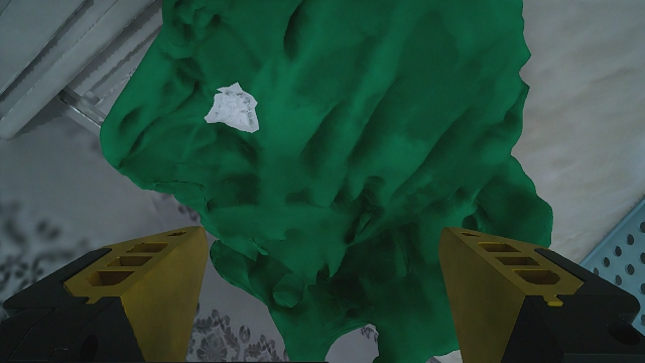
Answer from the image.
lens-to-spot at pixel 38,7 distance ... 19.1 cm
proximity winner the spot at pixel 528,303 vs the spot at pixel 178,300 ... the spot at pixel 528,303
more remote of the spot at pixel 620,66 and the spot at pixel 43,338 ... the spot at pixel 620,66
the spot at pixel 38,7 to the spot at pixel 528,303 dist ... 23.8 cm
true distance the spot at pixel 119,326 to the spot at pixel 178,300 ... 3.6 cm
